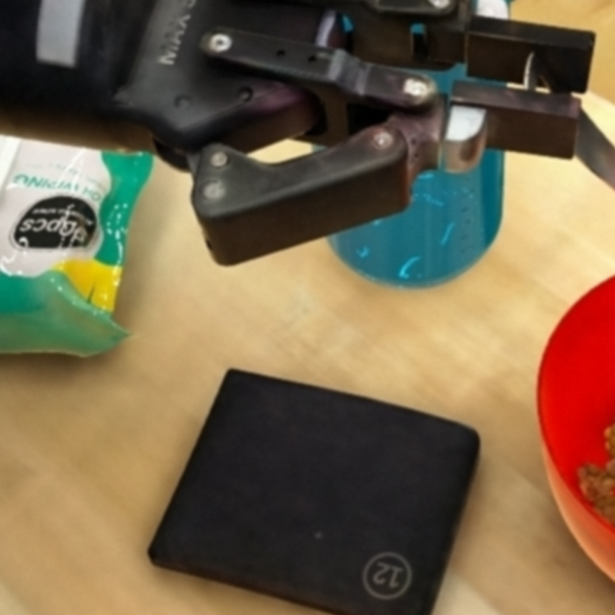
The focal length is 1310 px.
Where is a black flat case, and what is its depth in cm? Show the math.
Position in the image: (296, 521)
Edges: (188, 460), (456, 535)
Size in pixels = √((456 - 188)² + (535 - 460)²) = 278 px
Real size ≈ 12.0 cm
Depth = focal length × real size / size in pixels = 1310 × 12.0 / 278 = 56.5 cm
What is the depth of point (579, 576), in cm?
54.1
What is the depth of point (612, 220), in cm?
66.9
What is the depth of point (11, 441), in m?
0.59
